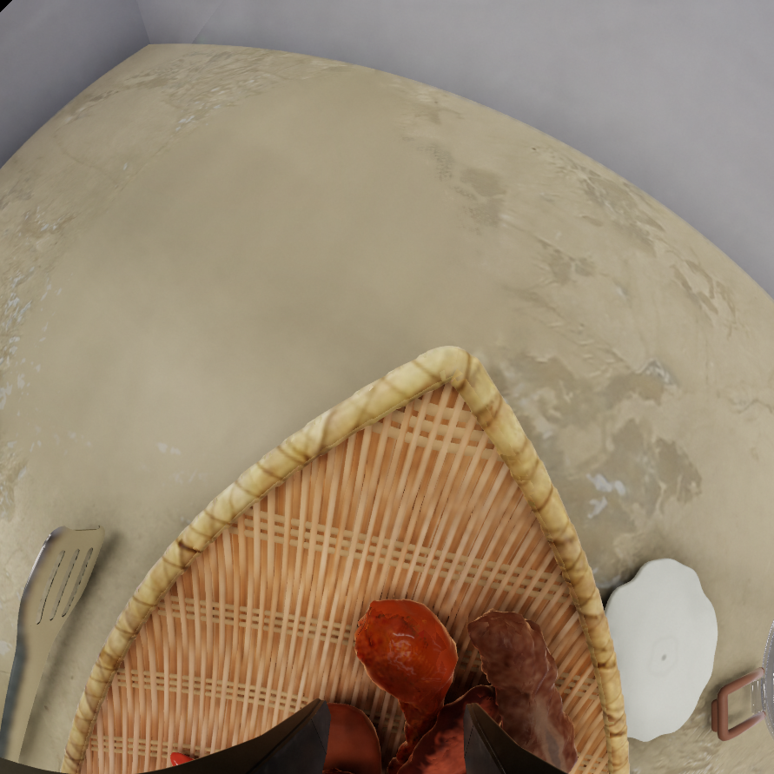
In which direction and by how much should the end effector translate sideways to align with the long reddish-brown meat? 3.2 centimetres right
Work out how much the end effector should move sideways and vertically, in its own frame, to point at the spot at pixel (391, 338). 0.3 centimetres left, 8.2 centimetres up
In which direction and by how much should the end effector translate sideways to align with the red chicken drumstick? 1.0 centimetres right
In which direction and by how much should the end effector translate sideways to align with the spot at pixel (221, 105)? 13.0 centimetres left
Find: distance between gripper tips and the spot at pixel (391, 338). 13.2 centimetres
